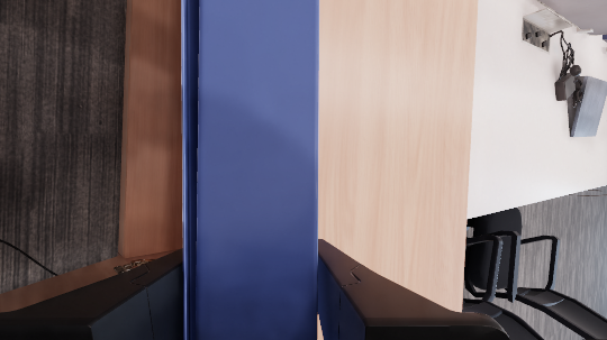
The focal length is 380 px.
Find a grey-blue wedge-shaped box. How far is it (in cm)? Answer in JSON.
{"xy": [590, 91], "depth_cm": 150.8}
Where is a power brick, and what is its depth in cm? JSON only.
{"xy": [563, 86], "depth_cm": 139.6}
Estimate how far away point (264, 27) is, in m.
0.109
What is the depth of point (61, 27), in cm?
104.3
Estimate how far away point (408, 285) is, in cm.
61.0
